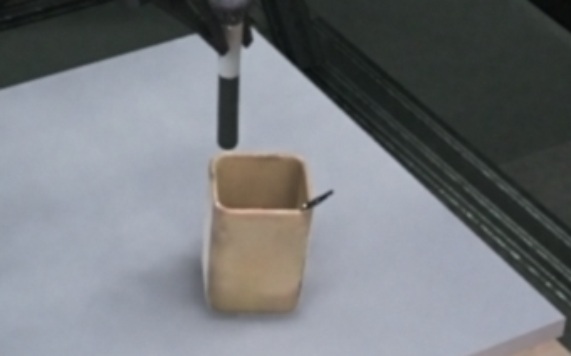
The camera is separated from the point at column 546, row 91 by 12.4 ft.
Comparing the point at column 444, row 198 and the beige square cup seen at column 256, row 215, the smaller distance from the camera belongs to the beige square cup seen at column 256, row 215.
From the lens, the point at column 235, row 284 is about 7.4 ft away.
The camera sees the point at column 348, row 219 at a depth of 7.9 ft.
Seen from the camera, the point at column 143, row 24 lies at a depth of 12.6 ft.
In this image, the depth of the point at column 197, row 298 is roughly 7.5 ft.
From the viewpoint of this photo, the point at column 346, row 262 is 7.7 ft away.
